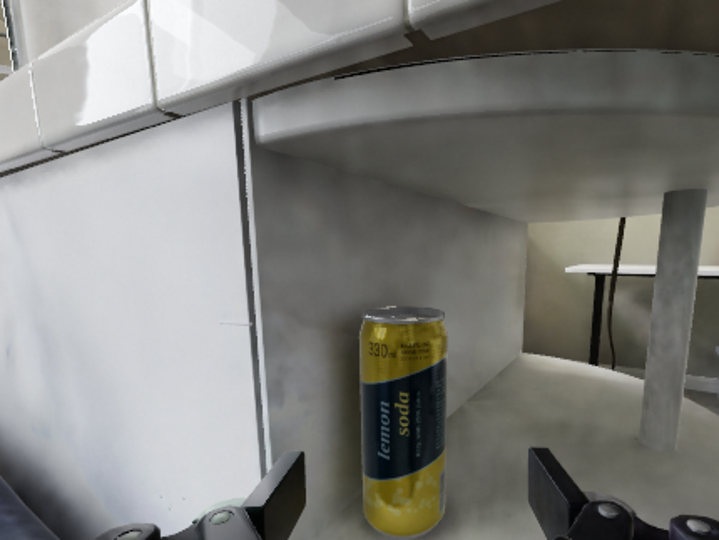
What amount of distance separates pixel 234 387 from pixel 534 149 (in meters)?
0.213

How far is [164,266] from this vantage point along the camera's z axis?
26.6cm

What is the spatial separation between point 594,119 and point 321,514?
27.3 centimetres

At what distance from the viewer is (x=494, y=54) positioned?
144 mm

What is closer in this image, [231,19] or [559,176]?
[231,19]

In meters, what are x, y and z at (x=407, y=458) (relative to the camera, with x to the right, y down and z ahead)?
(0.031, 0.116, 0.211)

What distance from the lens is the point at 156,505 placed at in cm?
30.6

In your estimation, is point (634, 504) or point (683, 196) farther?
point (683, 196)

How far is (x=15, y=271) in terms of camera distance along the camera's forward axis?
1.509 ft

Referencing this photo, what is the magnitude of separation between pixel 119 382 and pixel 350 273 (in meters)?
0.213

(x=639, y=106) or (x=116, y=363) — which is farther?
(x=116, y=363)

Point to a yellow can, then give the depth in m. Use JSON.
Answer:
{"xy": [417, 412], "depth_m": 0.210}

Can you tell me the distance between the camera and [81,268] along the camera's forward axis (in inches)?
13.81

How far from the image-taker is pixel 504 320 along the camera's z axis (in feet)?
1.772

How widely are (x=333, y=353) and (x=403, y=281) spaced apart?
98 mm

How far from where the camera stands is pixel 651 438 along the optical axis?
0.289 m

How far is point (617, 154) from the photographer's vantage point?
190 millimetres

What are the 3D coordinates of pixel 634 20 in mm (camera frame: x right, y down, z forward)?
(91, -80, 118)
